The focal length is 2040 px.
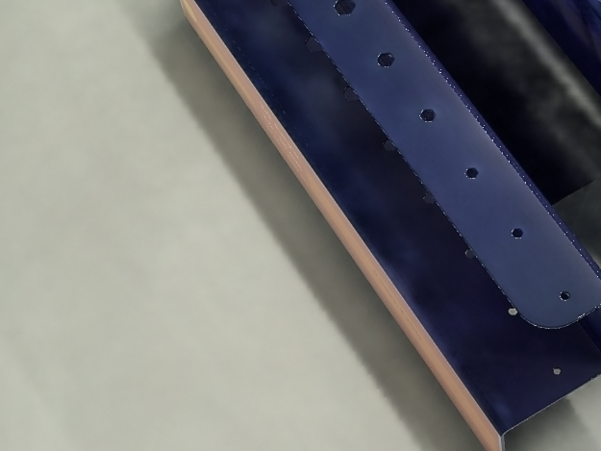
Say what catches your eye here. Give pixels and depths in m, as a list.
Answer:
- blue metal rack (559,13): 0.593 m

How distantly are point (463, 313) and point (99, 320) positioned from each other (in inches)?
4.47

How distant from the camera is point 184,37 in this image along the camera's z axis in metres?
0.67

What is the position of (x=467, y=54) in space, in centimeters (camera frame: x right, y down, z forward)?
(5.3, -5.5, 65.0)

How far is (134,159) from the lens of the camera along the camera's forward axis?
648mm

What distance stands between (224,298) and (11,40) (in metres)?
0.12

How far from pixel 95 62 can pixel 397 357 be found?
0.15 metres

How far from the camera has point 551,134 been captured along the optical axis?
24.98 inches

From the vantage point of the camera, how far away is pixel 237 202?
0.64 metres

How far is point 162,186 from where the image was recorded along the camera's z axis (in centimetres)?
64.3

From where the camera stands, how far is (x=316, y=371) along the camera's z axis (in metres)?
0.61

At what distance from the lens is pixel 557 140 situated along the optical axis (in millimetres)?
633

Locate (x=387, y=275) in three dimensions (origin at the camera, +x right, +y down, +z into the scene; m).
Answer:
(0.025, 0.014, 0.584)

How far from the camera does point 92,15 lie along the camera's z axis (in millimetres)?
675
